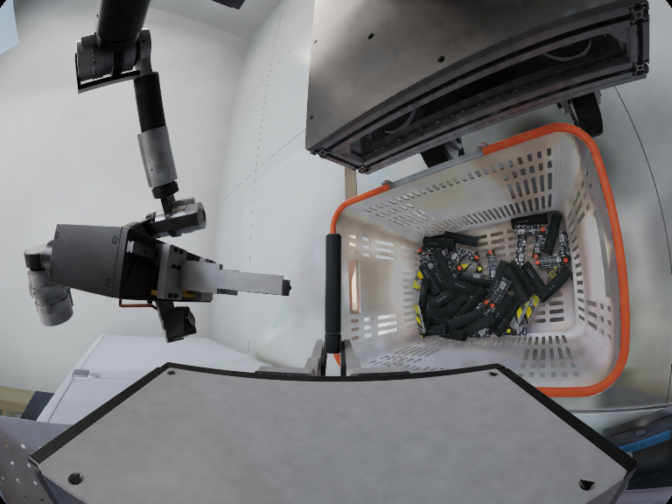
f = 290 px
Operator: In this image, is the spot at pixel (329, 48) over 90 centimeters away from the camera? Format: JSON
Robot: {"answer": false}
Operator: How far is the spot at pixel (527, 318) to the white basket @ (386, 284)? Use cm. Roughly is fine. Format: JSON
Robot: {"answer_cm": 31}
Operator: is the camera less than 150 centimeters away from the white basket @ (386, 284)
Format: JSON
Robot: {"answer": true}
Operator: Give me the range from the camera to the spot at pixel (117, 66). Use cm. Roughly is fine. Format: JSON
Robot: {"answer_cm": 33}
